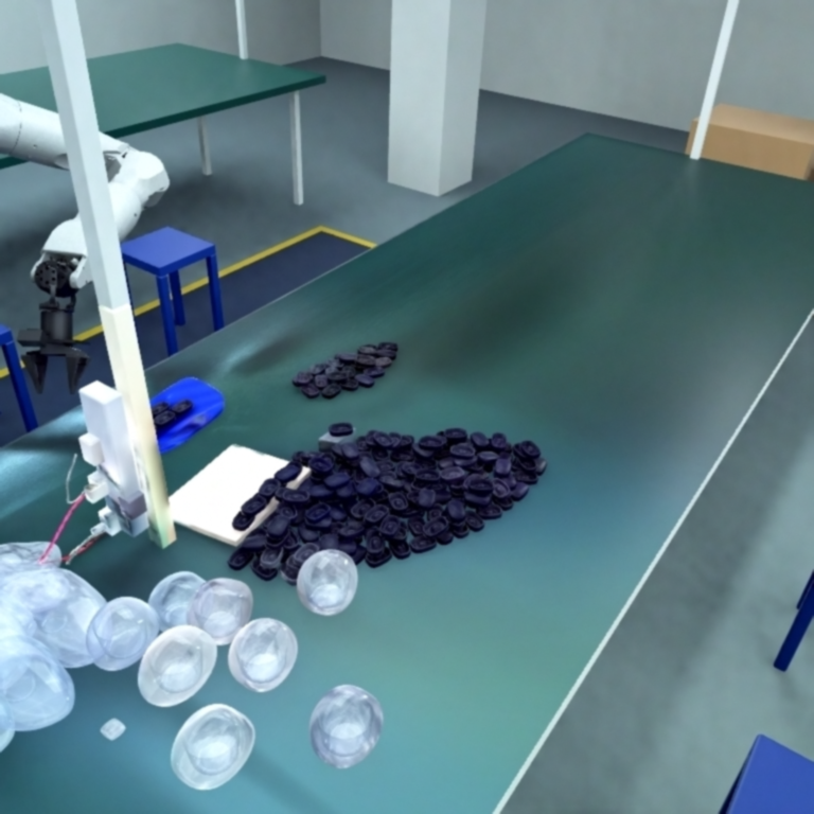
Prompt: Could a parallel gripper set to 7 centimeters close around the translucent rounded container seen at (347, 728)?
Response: No.

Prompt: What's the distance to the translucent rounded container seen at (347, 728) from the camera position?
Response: 105 centimeters.

